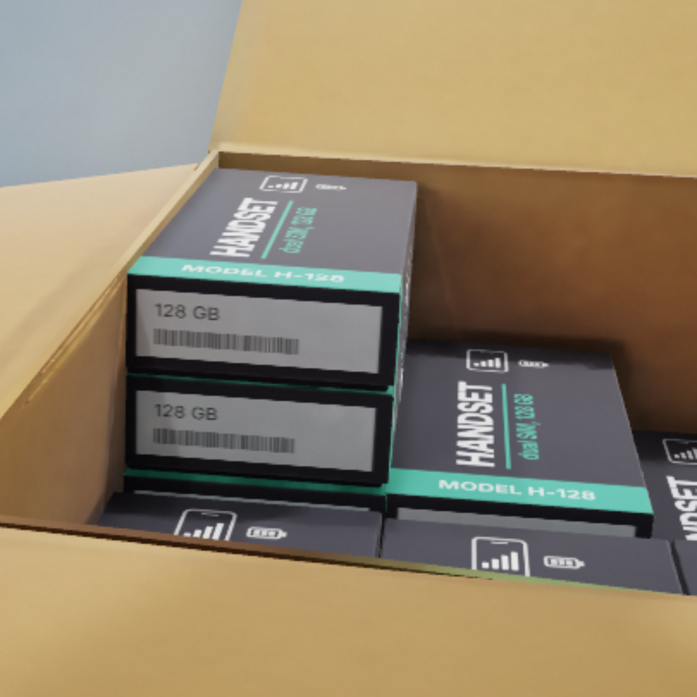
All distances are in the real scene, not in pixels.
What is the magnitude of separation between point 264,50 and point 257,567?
510 mm

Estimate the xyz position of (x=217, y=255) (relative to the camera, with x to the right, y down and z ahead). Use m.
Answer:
(-0.051, -0.037, 0.611)

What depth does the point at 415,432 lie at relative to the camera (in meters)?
0.664

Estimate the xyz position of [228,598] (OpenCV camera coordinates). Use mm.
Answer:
(-26, 54, 337)

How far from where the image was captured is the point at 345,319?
58.0 cm

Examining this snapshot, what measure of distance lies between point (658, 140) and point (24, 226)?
1.052ft

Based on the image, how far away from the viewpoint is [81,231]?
0.643 m

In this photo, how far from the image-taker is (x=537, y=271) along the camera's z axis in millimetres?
780

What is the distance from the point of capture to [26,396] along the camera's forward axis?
0.451 metres

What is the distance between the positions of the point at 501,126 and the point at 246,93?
13.2cm

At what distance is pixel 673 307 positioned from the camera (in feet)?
2.556

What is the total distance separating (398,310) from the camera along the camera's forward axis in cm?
57.8

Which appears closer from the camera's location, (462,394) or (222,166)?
(462,394)

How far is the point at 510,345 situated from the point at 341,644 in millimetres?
483

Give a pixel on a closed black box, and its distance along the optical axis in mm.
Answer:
(212,444), 602 mm

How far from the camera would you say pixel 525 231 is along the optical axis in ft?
2.543

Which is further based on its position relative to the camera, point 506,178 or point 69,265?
point 506,178

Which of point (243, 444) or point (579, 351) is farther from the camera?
point (579, 351)
